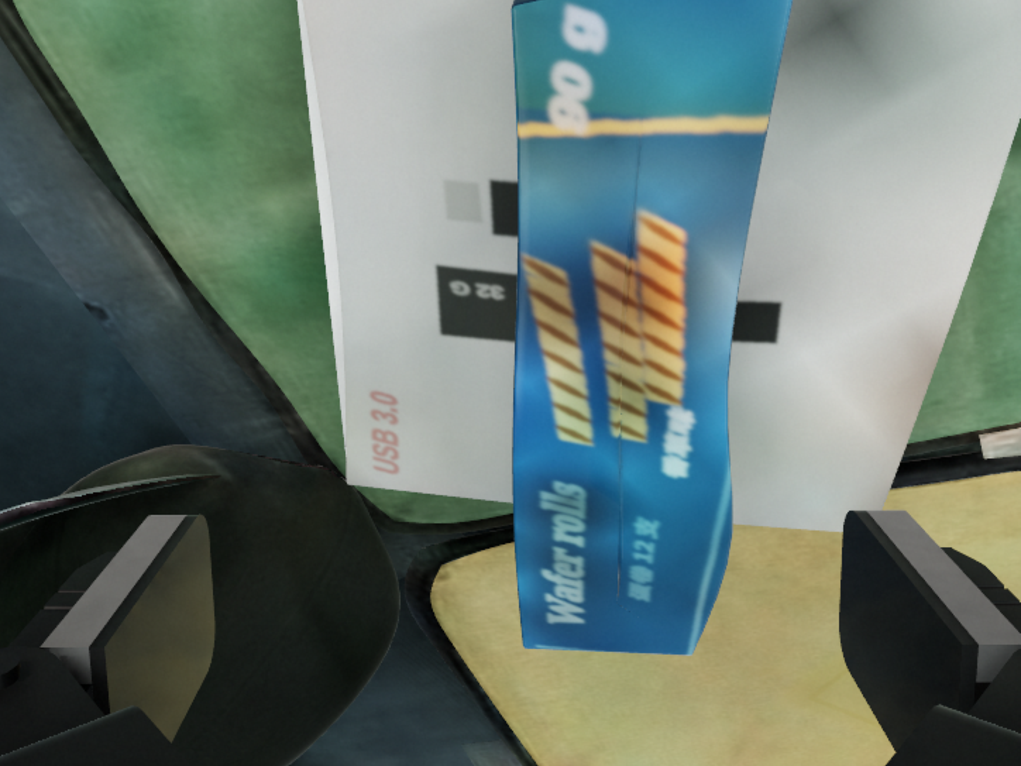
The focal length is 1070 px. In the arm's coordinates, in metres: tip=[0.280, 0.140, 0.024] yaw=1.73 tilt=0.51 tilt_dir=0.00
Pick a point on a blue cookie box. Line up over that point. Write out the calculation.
Blue cookie box: at (600, 429)
Going straight down, the gripper lands at: (553, 189)
Error right in the image ≈ 0.013 m
Error up in the image ≈ -0.066 m
Image right, in the arm's axes = (cos(yaw), sin(yaw)) = (cos(1.73), sin(1.73)) = (-0.159, 0.987)
Image up, in the arm's axes = (-sin(yaw), cos(yaw)) = (-0.987, -0.159)
Move = error right × image right + error up × image up = 0.013 × (-0.159, 0.987) + (-0.066) × (-0.987, -0.159) = (0.063, 0.023) m
New position = tip + move = (0.280, 0.140) + (0.063, 0.023) = (0.343, 0.163) m
Distance to move = √(0.063² + 0.023²) = 0.067 m
Lined up already (within 0.02 m)? 0.067 ≥ 0.02, so no
